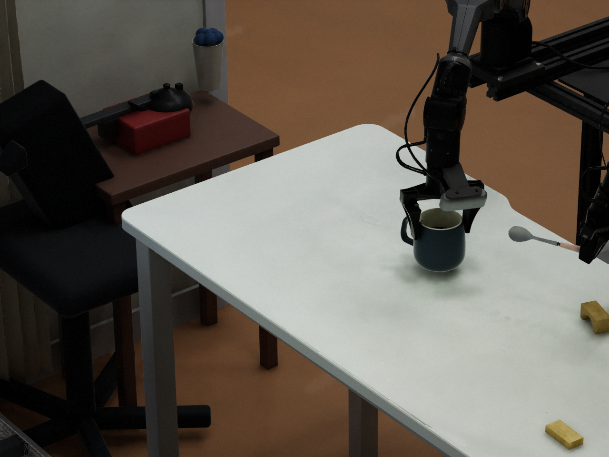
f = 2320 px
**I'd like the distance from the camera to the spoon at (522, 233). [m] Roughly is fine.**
3.9 metres

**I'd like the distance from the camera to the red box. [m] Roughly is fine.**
4.8 metres

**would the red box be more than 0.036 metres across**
Yes

